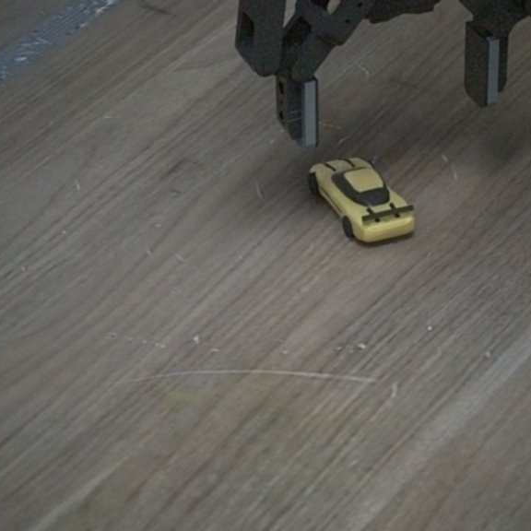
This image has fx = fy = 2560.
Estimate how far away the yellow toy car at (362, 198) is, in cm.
130.2
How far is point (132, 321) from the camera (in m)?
1.159
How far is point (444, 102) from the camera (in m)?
1.325
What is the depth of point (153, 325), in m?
1.156
